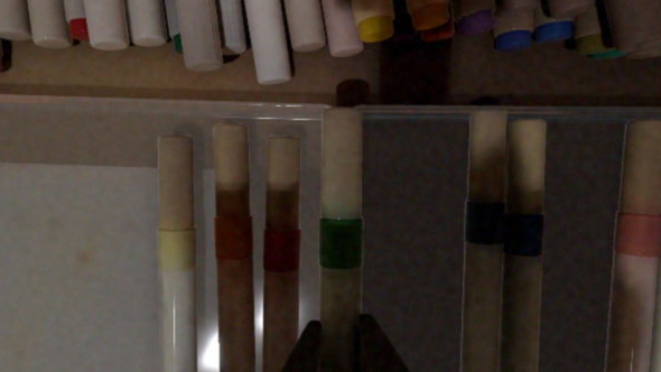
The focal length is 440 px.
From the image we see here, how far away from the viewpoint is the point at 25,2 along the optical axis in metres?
0.124

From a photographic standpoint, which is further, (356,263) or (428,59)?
(428,59)

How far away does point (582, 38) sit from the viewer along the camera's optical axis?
117 mm

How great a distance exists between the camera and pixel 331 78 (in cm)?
13.1

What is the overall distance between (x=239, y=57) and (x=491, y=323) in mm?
106

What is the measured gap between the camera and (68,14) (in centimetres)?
12.0

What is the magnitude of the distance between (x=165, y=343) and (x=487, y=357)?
0.300ft

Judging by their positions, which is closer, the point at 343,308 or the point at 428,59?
the point at 343,308

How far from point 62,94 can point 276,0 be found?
71 millimetres

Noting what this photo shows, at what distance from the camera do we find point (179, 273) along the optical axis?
0.401 feet

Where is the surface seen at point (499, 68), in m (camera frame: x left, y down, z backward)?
(-0.050, -0.035, -0.131)

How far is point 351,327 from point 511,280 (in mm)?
51

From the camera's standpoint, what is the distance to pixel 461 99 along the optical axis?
131 millimetres

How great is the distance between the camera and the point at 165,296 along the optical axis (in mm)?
123

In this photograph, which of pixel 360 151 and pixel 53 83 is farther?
pixel 53 83

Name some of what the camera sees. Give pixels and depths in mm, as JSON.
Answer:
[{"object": "marker", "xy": [347, 128], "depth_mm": 101}]

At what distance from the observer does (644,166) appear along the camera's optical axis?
0.121 metres

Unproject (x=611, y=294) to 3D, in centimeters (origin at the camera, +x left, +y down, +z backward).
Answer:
(-8.3, 3.2, -12.9)
